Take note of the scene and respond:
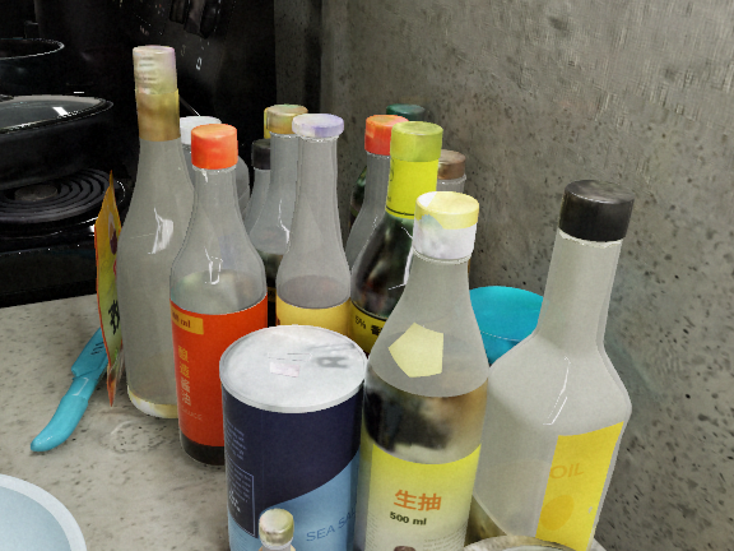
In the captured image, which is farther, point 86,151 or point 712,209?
point 86,151

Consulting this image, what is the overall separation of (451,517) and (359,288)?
0.146m

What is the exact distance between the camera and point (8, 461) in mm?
523

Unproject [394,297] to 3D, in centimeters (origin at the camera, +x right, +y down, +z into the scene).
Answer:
(1.7, 1.4, 44.3)

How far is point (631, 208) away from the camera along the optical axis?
1.076 feet

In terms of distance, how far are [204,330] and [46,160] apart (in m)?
0.431

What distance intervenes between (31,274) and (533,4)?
544mm

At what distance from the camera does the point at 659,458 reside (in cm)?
43.4

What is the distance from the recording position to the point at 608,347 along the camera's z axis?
1.501ft

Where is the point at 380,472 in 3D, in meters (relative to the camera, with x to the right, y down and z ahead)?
(0.007, 0.108, 0.397)

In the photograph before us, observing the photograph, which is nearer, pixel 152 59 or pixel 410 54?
pixel 152 59

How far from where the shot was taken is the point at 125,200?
854 mm

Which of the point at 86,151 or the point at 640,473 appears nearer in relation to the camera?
the point at 640,473

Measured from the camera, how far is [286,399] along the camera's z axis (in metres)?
0.388

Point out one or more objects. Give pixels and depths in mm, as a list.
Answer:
- frying pan [10,151]: 757 mm
- tall bottle [303,268]: 457 mm

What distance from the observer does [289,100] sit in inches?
34.67

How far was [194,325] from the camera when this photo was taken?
47.6 centimetres

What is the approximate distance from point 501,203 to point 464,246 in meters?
0.193
